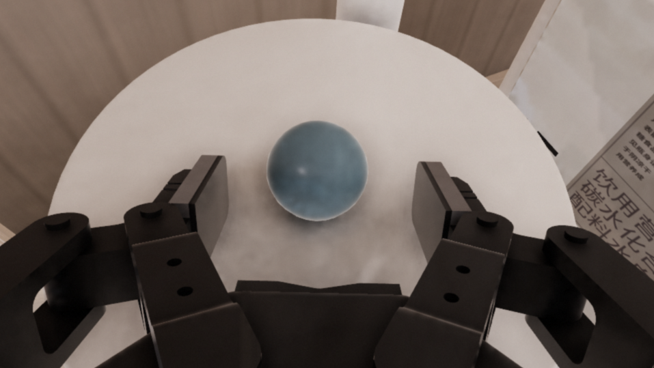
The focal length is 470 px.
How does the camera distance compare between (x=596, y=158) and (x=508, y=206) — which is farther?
(x=596, y=158)

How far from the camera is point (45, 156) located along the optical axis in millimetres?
492

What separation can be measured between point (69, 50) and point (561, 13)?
378 millimetres

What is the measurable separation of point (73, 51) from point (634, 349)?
1.467ft

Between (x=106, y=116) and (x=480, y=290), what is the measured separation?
0.158 m

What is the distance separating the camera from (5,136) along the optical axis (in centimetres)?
45.0

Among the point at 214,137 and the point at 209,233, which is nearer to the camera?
the point at 209,233

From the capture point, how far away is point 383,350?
6.1cm

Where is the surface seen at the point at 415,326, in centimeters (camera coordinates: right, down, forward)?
(1.2, 2.0, 6.6)

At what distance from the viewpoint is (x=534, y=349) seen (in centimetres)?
14.4

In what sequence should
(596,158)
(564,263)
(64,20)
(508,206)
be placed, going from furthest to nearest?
(64,20)
(596,158)
(508,206)
(564,263)

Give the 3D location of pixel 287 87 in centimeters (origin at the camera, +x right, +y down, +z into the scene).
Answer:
(-1.6, -3.9, 19.1)

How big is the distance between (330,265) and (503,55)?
0.664m

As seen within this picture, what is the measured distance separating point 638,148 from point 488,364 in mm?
215

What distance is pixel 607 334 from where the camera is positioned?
0.283ft

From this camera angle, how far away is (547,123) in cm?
28.5

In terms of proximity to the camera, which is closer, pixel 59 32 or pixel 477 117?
pixel 477 117

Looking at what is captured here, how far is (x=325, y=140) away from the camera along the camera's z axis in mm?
137

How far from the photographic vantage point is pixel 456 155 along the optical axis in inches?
7.00

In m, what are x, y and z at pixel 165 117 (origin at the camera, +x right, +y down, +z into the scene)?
(-0.063, -0.026, 0.182)

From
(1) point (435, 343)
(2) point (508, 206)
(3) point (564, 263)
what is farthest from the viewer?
(2) point (508, 206)

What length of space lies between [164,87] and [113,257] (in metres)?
0.103

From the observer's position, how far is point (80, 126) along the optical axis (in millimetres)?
478
